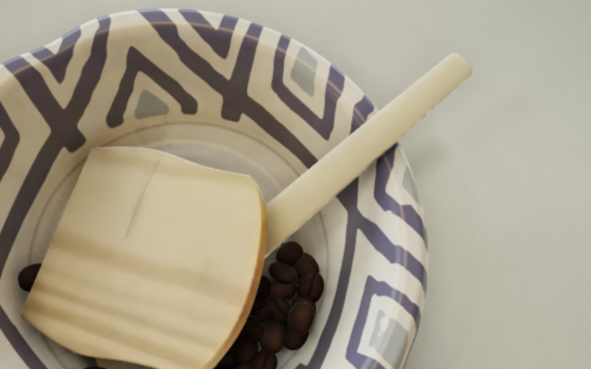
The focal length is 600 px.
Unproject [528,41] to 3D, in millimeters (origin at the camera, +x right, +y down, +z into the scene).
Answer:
(99, -60, 254)

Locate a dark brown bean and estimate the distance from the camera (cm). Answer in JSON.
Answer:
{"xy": [287, 251], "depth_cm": 20.3}

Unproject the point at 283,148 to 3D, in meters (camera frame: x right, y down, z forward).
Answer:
(-0.004, -0.013, 0.215)

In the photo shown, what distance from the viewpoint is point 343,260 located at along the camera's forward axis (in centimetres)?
19.9

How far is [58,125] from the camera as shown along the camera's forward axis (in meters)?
0.196

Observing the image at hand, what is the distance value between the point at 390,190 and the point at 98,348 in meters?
0.098

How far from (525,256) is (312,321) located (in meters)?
0.086

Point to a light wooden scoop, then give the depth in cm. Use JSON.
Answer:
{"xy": [146, 293], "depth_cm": 17.6}

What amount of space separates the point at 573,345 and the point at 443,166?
0.257ft

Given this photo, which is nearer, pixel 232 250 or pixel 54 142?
pixel 232 250

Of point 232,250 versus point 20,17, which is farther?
point 20,17

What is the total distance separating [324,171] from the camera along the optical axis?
183mm

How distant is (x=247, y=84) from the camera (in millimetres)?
205

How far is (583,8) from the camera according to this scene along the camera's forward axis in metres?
0.264

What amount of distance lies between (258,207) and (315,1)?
0.110m

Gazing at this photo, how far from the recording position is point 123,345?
0.565ft

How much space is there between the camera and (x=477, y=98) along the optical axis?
242 millimetres

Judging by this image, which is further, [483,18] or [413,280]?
[483,18]

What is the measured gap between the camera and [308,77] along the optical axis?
0.637 ft

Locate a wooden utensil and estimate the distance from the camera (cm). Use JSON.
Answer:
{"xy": [304, 190], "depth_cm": 18.2}
